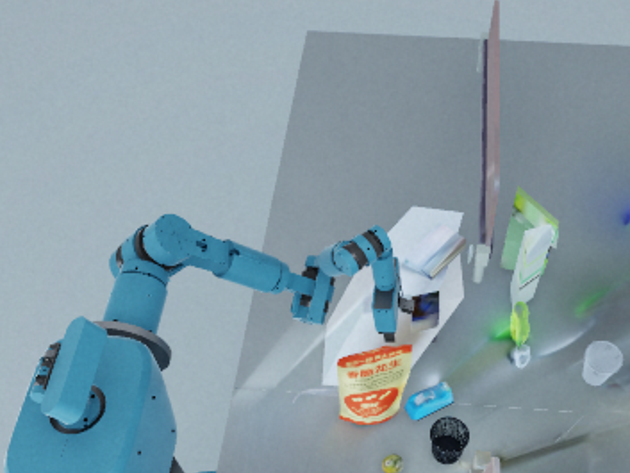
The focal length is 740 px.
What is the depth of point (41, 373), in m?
1.081
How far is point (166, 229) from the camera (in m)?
1.416
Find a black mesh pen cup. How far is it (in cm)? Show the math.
Pixel: (450, 448)
Opposite edges: (449, 415), (449, 464)
Span in the image = 464 - 415 = 49 px
Actual span ~ 11.3 cm
Distance from the camera = focal length * actual span / span in the image = 740 * 11.3 / 49 = 170.7 cm
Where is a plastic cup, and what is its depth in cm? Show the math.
Pixel: (596, 365)
Opposite edges: (583, 377), (615, 345)
Span in the image = sqrt((615 - 583)**2 + (377 - 345)**2) = 45 px
Actual span ~ 11.2 cm
Distance from the camera = focal length * actual span / span in the image = 740 * 11.2 / 45 = 184.2 cm
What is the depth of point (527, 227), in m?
1.949
